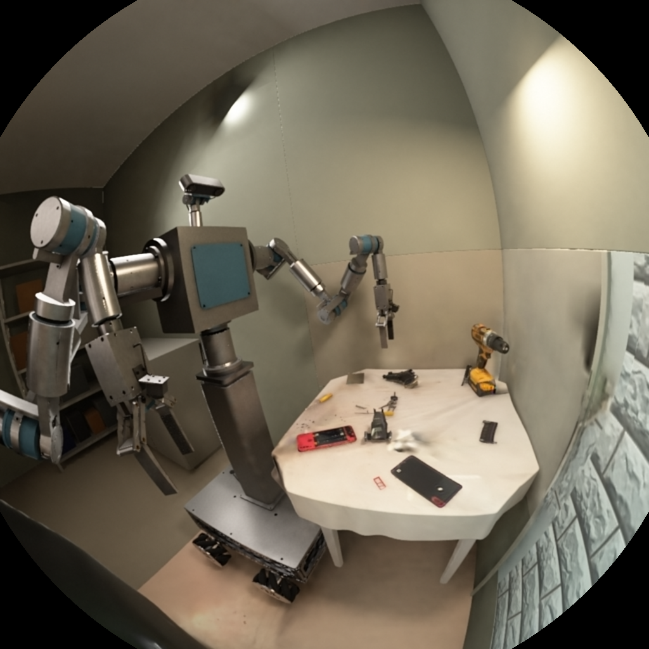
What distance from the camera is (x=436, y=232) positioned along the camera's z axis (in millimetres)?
902

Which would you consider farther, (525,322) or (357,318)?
(357,318)

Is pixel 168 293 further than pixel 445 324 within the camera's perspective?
No

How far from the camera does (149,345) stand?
1.636 m

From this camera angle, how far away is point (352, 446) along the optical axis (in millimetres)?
646

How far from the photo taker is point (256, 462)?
2.613 feet

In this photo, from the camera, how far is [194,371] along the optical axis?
155.1 centimetres

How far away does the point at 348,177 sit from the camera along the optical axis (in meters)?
0.973

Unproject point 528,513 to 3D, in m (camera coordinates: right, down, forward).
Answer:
(0.511, 0.475, 0.376)

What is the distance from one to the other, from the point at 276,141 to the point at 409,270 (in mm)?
899

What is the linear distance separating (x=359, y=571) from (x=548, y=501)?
862 mm

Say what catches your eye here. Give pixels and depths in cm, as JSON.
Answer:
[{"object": "yellow cordless drill", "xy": [479, 331], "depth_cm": 75.0}, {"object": "black phone holder", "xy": [378, 428], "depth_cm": 65.6}, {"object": "black rounded rectangular panel", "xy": [411, 477], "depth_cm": 49.5}, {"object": "red phone", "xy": [325, 442], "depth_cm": 66.8}]

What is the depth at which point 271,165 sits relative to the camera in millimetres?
1090

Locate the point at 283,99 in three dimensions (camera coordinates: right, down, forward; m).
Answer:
(-0.209, -1.148, 0.956)

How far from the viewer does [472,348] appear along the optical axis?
37.76 inches

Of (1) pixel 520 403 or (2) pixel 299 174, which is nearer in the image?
(1) pixel 520 403

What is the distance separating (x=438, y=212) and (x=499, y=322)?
1.668 feet

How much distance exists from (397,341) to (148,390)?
98.5 cm
